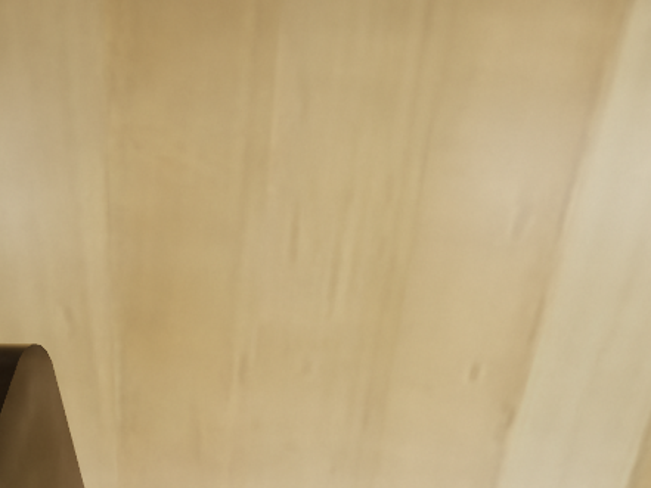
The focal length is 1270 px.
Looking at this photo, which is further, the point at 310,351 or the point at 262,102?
the point at 310,351

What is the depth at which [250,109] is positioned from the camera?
20.6 centimetres

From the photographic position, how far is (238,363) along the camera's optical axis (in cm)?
24.2

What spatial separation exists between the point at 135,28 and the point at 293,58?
0.03 metres

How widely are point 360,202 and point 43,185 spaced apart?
5.4 centimetres

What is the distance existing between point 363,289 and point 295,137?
3.4cm

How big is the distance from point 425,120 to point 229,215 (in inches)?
1.54

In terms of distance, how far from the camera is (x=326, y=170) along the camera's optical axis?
212 mm

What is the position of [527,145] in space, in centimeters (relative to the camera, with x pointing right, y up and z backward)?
(3.3, 1.6, -20.7)

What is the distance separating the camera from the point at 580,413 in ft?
0.80

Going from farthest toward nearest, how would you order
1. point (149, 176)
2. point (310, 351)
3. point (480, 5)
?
1. point (310, 351)
2. point (149, 176)
3. point (480, 5)

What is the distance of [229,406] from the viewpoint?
0.25 metres

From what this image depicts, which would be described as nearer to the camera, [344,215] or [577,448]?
[344,215]

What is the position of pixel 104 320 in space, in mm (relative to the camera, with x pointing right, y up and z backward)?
(-41, -14, -237)

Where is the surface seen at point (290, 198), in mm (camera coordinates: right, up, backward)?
(-6, 8, -217)

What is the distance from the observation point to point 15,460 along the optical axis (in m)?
0.08

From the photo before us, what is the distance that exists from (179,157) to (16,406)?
133 mm

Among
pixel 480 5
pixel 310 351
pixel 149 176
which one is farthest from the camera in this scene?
pixel 310 351

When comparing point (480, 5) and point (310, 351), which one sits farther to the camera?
point (310, 351)

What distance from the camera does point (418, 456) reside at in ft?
0.84

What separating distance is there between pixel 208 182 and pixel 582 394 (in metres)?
0.08

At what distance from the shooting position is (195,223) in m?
0.22

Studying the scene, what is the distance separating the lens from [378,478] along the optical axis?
26.0 centimetres
